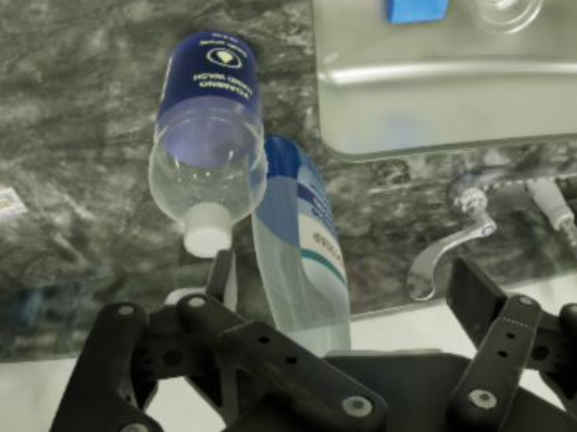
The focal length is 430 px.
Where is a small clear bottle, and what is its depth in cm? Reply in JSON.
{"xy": [207, 117], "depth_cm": 20.3}
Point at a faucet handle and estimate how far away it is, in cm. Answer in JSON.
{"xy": [426, 286], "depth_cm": 41.6}
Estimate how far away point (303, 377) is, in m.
0.080
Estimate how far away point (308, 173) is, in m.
0.353
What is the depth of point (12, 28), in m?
0.243
